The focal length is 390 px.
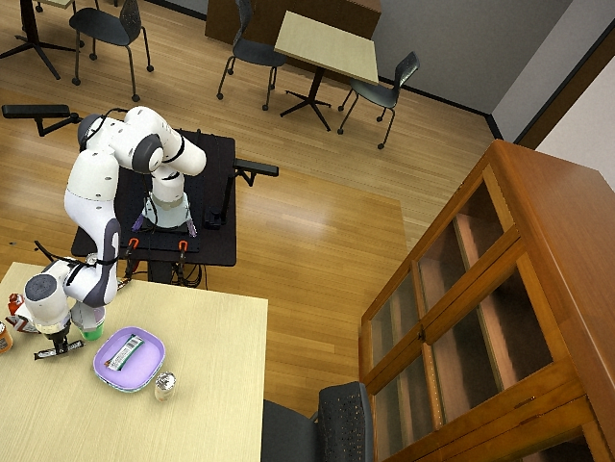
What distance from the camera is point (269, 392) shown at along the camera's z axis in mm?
2053

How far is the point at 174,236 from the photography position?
158.8 centimetres

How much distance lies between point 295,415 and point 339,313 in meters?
0.983

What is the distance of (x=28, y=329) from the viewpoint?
1212 mm

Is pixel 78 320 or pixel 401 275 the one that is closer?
pixel 78 320

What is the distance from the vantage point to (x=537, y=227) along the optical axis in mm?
1139

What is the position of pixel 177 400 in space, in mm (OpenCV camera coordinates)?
(-409, 533, 1239)

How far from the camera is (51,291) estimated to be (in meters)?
0.974

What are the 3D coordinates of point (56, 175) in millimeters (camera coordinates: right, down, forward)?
(-1646, -362, 2585)

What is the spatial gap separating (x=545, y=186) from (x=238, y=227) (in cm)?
192.2

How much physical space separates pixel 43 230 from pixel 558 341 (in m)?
2.540

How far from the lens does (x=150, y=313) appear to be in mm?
1400

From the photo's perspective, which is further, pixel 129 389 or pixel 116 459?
pixel 129 389

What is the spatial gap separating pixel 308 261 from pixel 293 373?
2.669ft

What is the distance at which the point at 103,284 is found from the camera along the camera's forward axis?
1.048m

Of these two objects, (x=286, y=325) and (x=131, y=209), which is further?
(x=286, y=325)

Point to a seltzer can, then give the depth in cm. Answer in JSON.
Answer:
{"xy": [165, 387], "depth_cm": 115.9}

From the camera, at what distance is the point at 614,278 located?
1.066m

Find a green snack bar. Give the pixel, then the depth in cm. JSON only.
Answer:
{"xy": [111, 363], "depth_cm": 121.5}
